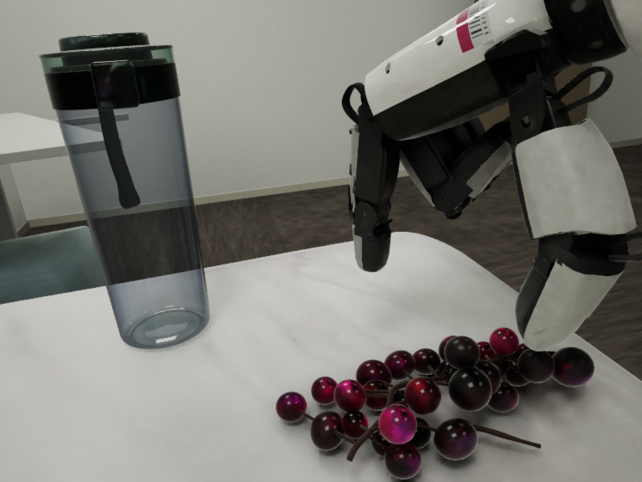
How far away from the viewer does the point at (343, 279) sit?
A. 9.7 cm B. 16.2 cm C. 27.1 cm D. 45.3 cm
D

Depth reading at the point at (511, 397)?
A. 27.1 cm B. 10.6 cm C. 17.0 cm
A

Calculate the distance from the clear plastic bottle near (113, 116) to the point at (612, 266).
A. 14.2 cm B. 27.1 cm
B

